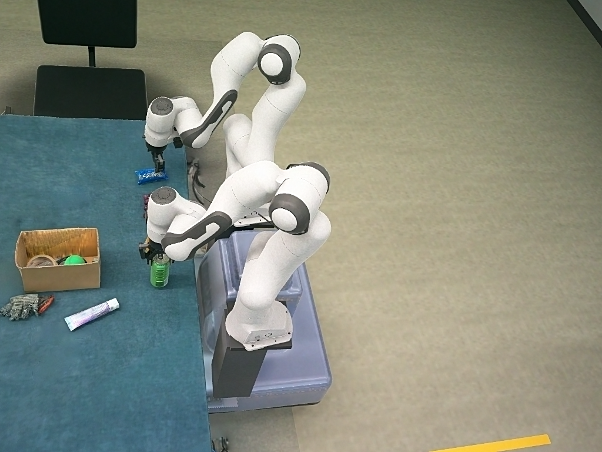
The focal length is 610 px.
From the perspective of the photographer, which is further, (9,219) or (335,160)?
(335,160)

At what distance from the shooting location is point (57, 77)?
296.7 cm

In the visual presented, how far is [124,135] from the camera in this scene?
2444 millimetres

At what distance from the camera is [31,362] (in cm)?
182.1

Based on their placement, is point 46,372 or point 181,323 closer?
point 46,372

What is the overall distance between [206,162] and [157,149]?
1.356 m

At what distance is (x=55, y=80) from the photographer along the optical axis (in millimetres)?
2955

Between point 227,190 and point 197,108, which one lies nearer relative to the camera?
point 227,190

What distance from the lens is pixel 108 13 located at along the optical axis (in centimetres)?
286.3

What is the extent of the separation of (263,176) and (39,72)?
197.5 cm

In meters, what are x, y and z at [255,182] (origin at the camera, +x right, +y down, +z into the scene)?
(-0.113, -0.107, 1.517)

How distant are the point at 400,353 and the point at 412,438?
1.348 feet

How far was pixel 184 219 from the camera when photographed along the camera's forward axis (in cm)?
171.4

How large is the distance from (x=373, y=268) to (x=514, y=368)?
2.824ft

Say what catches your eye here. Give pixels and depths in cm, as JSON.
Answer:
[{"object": "cardboard box", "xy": [42, 241], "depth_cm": 194.9}, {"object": "grey glove", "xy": [36, 305], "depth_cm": 190.2}, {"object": "blue snack packet", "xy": [141, 174], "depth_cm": 229.7}]

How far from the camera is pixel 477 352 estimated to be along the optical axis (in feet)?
10.109

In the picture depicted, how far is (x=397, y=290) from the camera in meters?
3.208

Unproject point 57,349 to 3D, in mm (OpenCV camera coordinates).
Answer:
(-739, 374, 1862)
